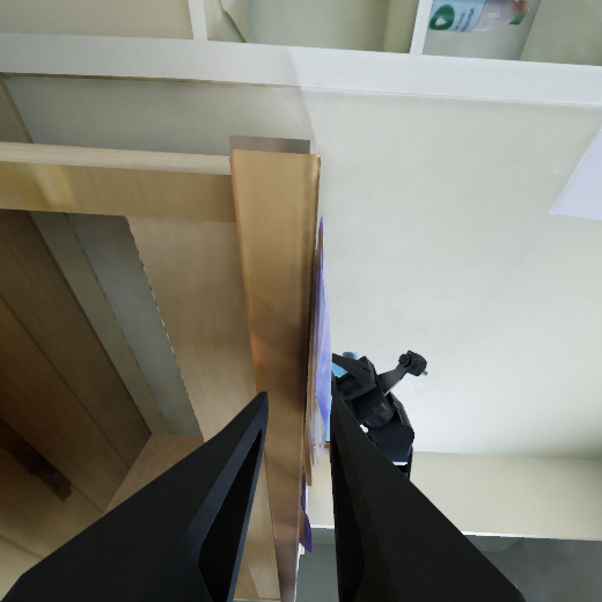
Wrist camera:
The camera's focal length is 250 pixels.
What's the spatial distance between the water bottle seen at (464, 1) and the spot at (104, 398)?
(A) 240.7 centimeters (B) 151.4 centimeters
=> B
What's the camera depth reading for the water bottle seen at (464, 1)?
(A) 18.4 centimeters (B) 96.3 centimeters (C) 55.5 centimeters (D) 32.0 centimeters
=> C
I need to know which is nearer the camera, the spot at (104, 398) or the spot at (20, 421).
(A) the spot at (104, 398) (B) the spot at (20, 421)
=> B
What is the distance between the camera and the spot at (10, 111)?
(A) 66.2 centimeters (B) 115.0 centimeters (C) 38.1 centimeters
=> A
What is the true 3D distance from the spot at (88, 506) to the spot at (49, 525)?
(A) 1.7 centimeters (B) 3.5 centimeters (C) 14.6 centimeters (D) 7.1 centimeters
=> C
